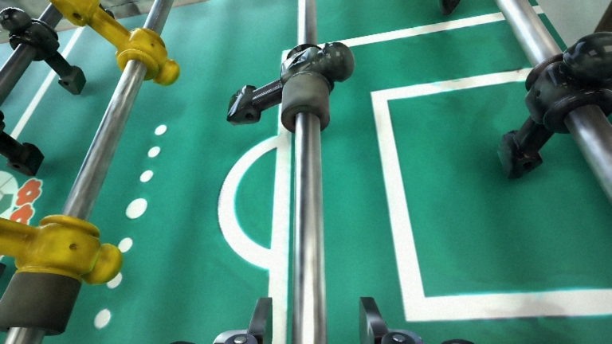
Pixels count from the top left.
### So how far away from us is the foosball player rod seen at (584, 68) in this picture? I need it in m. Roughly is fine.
0.16 metres.

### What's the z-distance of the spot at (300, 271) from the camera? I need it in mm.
155 millimetres.

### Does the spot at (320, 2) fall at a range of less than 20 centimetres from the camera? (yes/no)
No.

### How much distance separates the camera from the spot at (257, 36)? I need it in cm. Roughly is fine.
41 centimetres.

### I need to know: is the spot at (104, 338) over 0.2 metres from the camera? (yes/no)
Yes.

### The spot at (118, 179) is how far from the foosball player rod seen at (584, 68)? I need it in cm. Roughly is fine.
36 centimetres.

